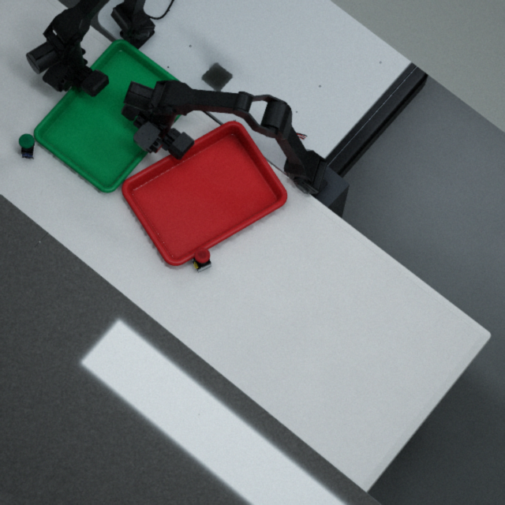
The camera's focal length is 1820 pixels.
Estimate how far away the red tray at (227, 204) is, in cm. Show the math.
Actual size: about 34.3 cm
Edge pixels: (143, 228), (264, 157)
Size in pixels = sqrt((264 - 143)^2 + (228 - 157)^2) = 140 px
Depth = focal length * actual size / size in pixels = 1820 * 34.3 / 140 = 445.9 cm
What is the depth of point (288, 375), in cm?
431.2
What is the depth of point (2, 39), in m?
4.556
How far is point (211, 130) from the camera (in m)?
4.462
